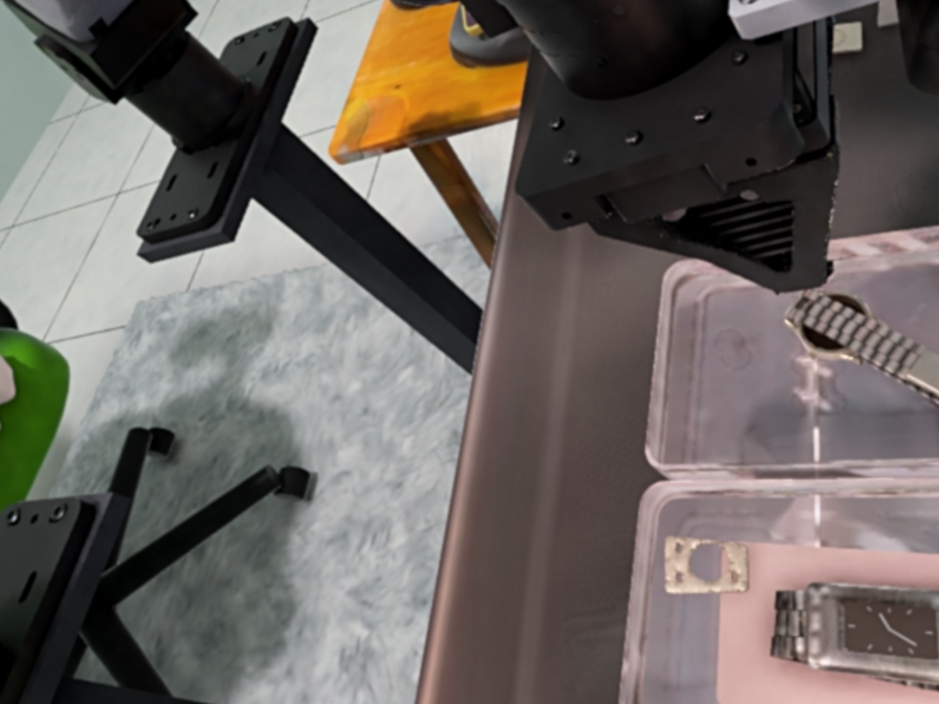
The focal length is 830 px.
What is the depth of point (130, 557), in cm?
122.0
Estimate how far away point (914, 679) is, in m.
0.236
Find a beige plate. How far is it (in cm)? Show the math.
Location: (723, 586)
Edges: (665, 564), (748, 564)
Apparent size = 748 - 665 = 83 px
Physical size ~ 3.0 cm
Depth = focal length * physical size / apparent size = 830 * 3.0 / 83 = 30.0 cm
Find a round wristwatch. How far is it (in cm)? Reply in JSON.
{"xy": [833, 315], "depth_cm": 31.1}
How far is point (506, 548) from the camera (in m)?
0.320
